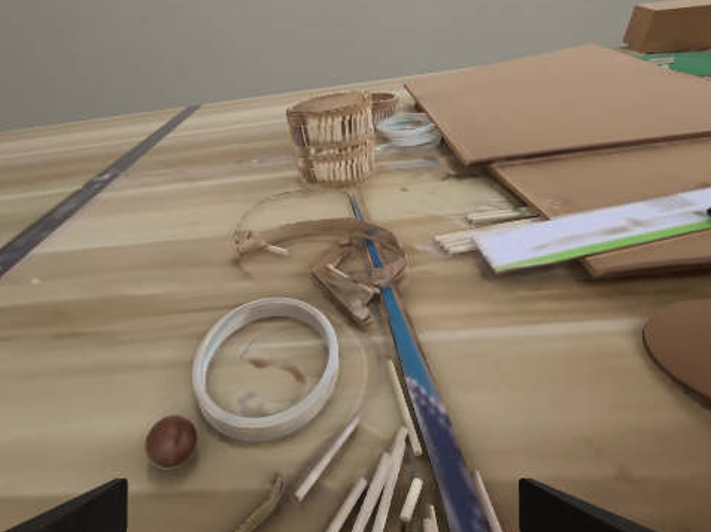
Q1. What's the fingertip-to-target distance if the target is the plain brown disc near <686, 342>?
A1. Looks like 22.8 cm.

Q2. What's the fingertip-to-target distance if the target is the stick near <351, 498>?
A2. Looks like 7.8 cm.

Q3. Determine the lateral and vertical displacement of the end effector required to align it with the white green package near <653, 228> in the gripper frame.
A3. The gripper should go 24.9 cm right and 7.1 cm up.

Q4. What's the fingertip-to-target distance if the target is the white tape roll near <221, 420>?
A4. Looks like 11.0 cm.

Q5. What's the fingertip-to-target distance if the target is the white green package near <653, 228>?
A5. Looks like 30.2 cm.

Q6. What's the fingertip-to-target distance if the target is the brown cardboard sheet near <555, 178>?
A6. Looks like 35.7 cm.

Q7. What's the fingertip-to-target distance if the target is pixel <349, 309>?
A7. Looks like 14.9 cm.

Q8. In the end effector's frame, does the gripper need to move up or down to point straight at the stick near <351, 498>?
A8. To aim directly at the stick near <351, 498>, the end effector must shift, in its own frame, down.

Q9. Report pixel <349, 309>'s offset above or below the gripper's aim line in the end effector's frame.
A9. In the gripper's own frame, the vertical correction needed to align with pixel <349, 309> is 1.5 cm up.

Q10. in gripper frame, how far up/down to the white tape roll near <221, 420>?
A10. Go 3.2 cm down.

